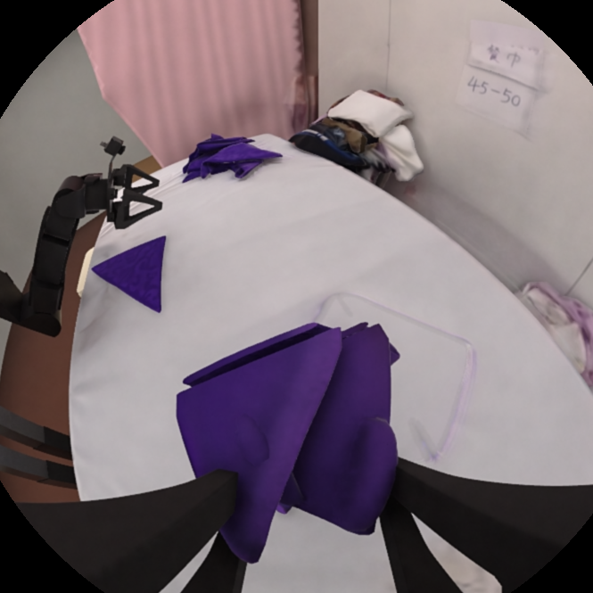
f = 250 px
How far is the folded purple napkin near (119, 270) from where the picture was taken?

Somewhere near 463 millimeters.

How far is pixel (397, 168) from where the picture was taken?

Somewhere near 768 millimeters.

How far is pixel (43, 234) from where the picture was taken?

Somewhere near 269 millimeters.

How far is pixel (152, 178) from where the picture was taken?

Somewhere near 397 millimeters.

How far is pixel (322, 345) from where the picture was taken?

Somewhere near 70 millimeters.

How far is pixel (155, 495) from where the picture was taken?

Somewhere near 26 millimeters.

